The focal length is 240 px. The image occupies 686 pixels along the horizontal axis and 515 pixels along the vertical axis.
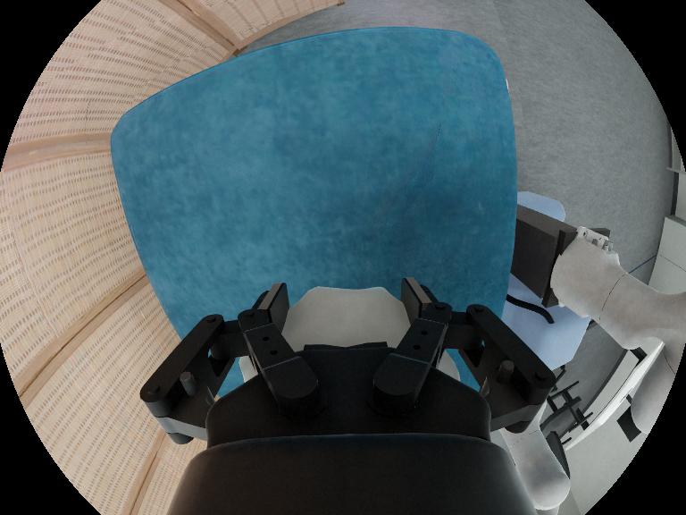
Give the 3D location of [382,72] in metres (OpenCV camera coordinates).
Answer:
(0.053, -0.246, 0.257)

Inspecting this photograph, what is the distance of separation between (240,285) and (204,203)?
148 millimetres

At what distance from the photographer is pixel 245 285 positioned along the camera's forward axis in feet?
1.251

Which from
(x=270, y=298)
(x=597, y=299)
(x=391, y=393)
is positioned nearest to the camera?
(x=391, y=393)

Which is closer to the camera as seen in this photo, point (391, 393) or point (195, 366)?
point (391, 393)

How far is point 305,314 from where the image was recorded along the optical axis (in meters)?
0.130

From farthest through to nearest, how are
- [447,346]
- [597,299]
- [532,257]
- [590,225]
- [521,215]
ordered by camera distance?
[590,225] → [521,215] → [532,257] → [597,299] → [447,346]

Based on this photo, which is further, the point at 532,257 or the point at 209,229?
the point at 532,257

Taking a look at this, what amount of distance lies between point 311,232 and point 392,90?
0.231 metres

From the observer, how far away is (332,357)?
7.9 cm

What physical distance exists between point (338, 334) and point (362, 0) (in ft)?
4.221

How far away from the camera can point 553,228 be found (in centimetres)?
39.3

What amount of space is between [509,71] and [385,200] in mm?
1191

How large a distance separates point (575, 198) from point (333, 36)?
160.8 cm

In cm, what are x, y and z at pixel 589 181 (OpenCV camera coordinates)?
(156.8, -47.9, 91.7)

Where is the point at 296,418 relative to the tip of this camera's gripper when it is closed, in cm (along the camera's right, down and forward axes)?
(-1.3, 1.9, -10.0)

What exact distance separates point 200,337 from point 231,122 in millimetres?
311

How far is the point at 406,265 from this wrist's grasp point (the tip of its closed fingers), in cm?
23.6

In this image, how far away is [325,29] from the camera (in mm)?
712

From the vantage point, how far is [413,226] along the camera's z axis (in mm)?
342

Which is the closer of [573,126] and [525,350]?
[525,350]

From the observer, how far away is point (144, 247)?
1.159 ft

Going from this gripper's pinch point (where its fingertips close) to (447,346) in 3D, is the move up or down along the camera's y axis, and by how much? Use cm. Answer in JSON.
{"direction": "down", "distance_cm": 1.9}

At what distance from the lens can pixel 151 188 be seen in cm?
31.2

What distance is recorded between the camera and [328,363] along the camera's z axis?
0.076 m

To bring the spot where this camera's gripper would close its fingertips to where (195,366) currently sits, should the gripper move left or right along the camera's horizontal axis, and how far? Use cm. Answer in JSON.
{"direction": "left", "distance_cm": 5.6}

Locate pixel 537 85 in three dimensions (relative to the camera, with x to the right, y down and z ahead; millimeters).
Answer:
(1006, -891, 743)
